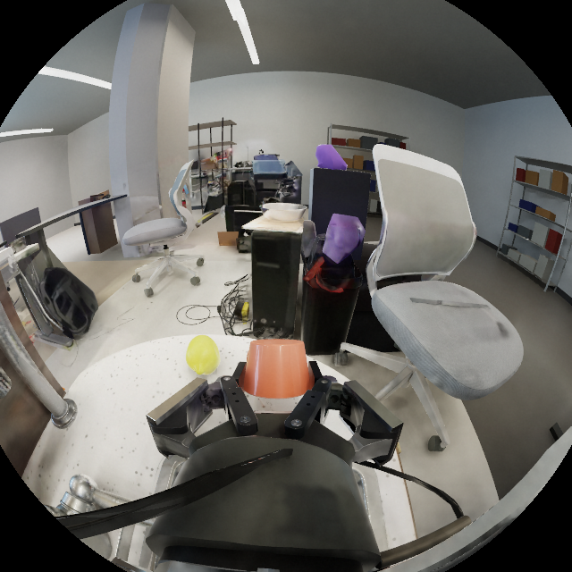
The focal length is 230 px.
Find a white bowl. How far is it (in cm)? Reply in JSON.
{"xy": [285, 214], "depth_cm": 93.3}
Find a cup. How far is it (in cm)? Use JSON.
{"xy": [274, 364], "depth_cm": 15.9}
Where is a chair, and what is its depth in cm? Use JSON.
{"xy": [460, 365], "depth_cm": 36.8}
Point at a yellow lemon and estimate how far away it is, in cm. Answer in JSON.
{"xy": [202, 350], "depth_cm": 22.3}
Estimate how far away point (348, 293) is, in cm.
82.7
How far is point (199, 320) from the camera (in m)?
1.22
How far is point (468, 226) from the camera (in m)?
0.62
